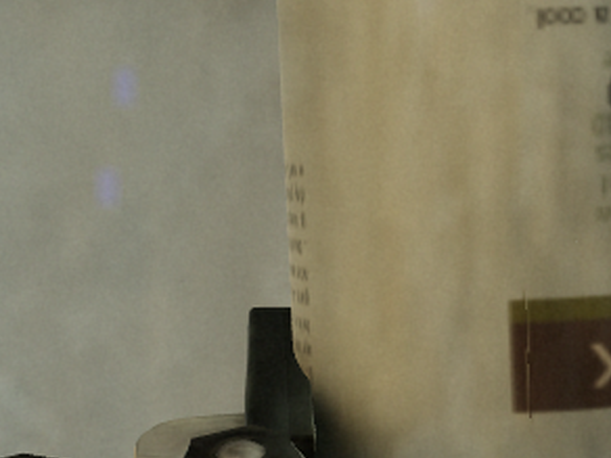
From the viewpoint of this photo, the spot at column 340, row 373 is 13.5 centimeters away.
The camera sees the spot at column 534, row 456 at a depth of 12.5 centimeters.
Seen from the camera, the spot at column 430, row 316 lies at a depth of 12.7 centimeters.
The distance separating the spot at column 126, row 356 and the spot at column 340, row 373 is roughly 19.5 centimeters.
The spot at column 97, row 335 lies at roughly 31.4 centimeters from the camera.
